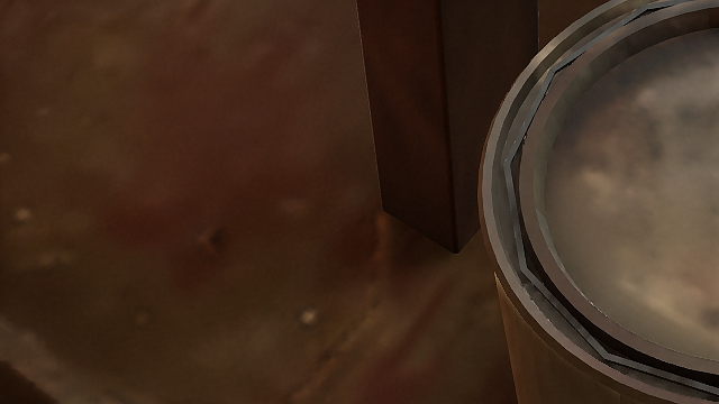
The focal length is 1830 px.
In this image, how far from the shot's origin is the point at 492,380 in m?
0.52

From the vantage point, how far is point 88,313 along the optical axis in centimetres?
55.5

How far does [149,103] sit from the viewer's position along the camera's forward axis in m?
0.60

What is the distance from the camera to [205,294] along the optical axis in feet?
1.81

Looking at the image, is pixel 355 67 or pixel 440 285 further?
pixel 355 67

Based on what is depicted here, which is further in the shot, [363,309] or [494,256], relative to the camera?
[363,309]

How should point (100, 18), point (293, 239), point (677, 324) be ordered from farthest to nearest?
point (100, 18) > point (293, 239) > point (677, 324)

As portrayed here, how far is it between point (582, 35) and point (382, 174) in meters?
0.14

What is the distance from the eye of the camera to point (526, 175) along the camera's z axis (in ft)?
1.30

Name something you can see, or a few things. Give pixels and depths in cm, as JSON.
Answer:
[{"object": "metal can", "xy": [510, 159], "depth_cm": 40.2}]

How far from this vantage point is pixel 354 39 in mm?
599

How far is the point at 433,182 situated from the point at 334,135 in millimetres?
63

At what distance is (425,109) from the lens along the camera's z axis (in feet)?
1.64

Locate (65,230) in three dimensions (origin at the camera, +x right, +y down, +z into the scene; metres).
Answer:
(-0.092, 0.009, 0.574)

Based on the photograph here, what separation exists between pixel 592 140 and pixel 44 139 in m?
0.24

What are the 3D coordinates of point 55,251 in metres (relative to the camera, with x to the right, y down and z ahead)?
(-0.095, 0.016, 0.570)

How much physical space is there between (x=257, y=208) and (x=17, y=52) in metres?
0.11

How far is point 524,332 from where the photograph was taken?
1.284 ft
